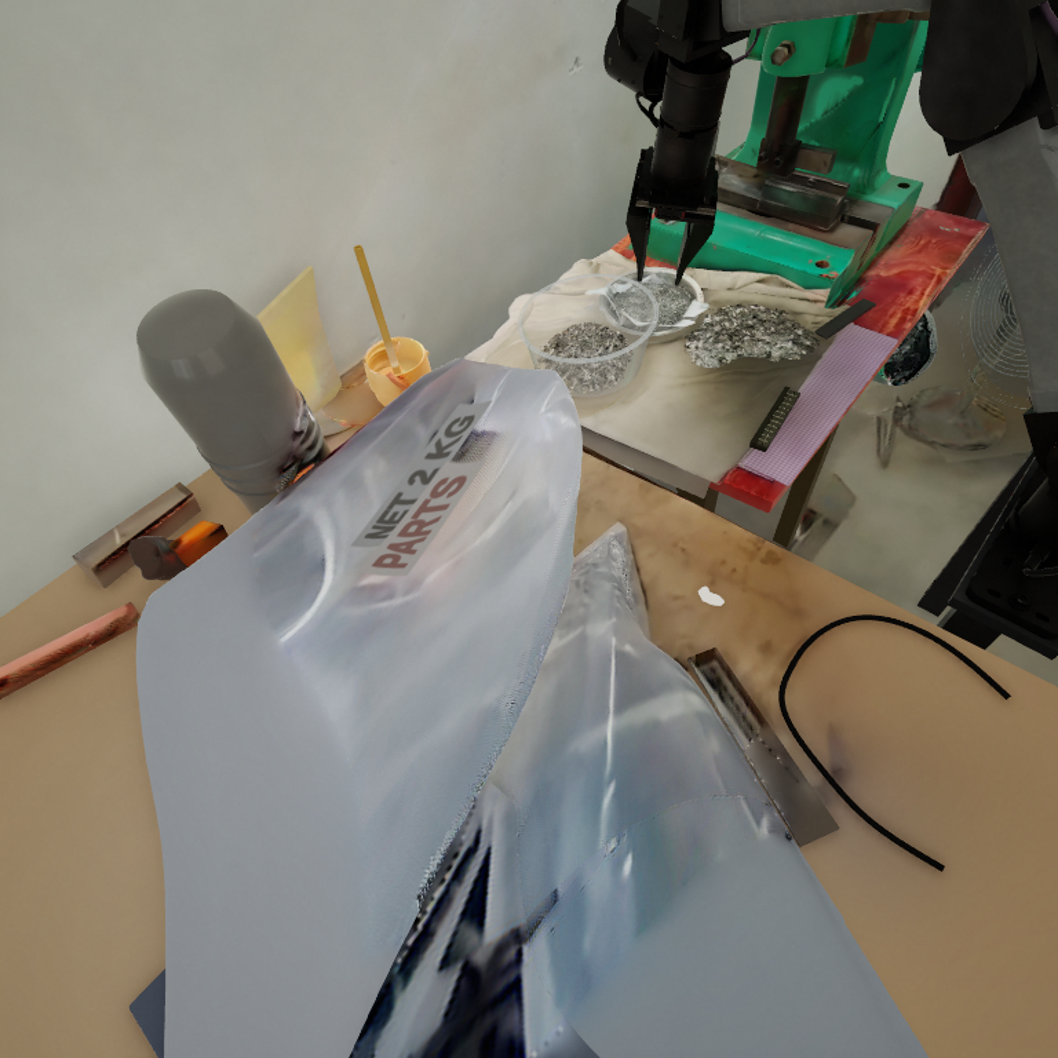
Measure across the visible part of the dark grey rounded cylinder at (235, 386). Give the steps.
Actual size ≈ 9.6 cm
Edge pixels: (181, 427), (278, 355)
Size in the image = sqrt((278 - 181)^2 + (427 - 355)^2) = 121 px
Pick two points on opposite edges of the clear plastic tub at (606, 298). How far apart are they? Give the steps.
Actual size ≈ 13.6 cm
Edge pixels: (519, 336), (648, 336)
Size in the image = 648 - 519 = 129 px
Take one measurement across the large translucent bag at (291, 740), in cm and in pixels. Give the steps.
Actual size ≈ 47.3 cm
Edge pixels: (165, 994), (481, 362)
Size in the image = sqrt((481 - 165)^2 + (994 - 362)^2) = 707 px
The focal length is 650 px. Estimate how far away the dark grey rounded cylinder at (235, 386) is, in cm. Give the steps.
Distance = focal length * actual size / size in the image = 650 * 9.6 / 121 = 51.6 cm
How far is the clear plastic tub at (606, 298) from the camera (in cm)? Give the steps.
Distance = focal length * actual size / size in the image = 650 * 13.6 / 129 = 68.5 cm
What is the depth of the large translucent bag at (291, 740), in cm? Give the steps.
Distance = focal length * actual size / size in the image = 650 * 47.3 / 707 = 43.5 cm
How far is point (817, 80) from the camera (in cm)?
78.2
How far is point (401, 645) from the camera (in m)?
0.444
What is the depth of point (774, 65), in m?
0.683
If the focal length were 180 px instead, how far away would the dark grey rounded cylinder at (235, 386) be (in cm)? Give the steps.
Distance = focal length * actual size / size in the image = 180 * 9.6 / 121 = 14.3 cm
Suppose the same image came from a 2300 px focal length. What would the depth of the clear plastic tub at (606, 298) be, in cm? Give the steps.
Distance = focal length * actual size / size in the image = 2300 * 13.6 / 129 = 242.5 cm
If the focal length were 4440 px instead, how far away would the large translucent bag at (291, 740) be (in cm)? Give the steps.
Distance = focal length * actual size / size in the image = 4440 * 47.3 / 707 = 297.0 cm
